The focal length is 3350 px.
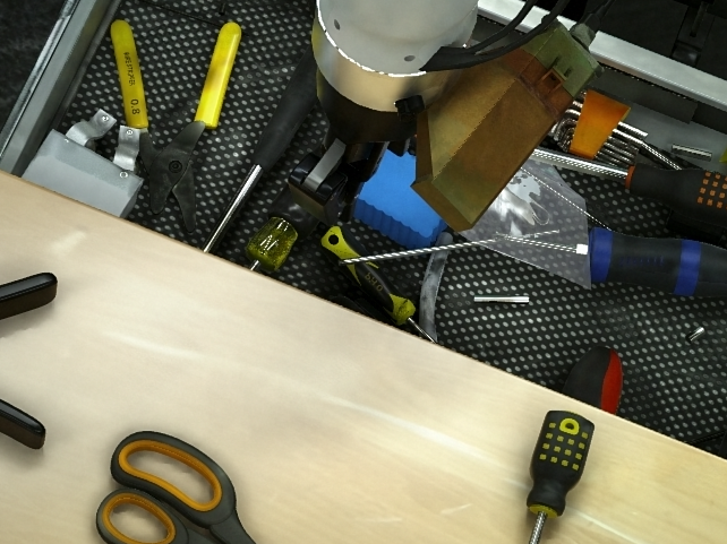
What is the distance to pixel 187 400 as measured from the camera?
6.327 feet

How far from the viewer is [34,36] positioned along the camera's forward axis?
9.858 feet

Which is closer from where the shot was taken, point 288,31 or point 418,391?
point 418,391

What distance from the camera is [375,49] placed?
179.4 cm

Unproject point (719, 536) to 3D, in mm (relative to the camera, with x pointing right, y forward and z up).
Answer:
(205, 1926, -153)

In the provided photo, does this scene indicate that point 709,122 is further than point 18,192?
Yes

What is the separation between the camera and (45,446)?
1.908 m

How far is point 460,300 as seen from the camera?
6.928ft

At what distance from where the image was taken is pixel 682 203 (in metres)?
2.111

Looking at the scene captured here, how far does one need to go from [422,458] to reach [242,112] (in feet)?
1.073

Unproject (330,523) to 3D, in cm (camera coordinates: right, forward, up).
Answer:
(-1.9, 190.6, -14.3)

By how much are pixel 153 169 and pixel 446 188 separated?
1.100 ft

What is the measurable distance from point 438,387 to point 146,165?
28.6 centimetres

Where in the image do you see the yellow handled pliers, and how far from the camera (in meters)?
[173, 172], 2.120 meters

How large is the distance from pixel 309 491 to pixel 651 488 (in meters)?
0.199

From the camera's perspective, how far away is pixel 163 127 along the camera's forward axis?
2.142m

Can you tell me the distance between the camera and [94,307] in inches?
76.67
